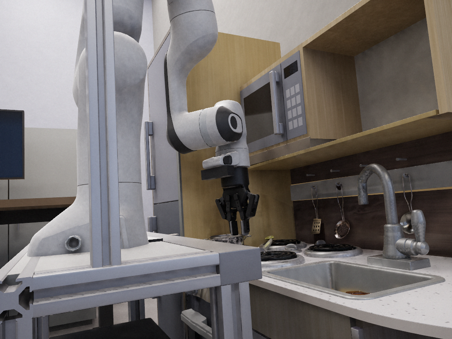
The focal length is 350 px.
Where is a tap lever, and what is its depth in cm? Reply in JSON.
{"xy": [421, 224], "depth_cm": 58.9}
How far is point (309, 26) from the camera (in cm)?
118.0
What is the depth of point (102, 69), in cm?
41.0
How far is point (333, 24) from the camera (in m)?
0.731
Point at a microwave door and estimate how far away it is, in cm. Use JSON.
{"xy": [266, 98], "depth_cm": 96.3}
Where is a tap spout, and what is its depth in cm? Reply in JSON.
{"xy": [363, 178], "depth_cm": 71.7}
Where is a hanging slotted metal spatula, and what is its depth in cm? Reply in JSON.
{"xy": [317, 231], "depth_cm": 100.2}
